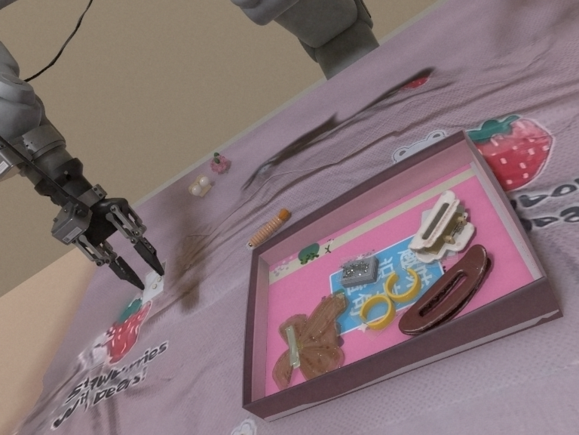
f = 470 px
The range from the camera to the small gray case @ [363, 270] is 0.53 meters.
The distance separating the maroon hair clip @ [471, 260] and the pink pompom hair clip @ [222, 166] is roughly 0.62 meters.
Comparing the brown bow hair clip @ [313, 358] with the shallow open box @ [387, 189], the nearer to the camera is the brown bow hair clip.
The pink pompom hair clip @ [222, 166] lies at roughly 0.97 meters from the camera.
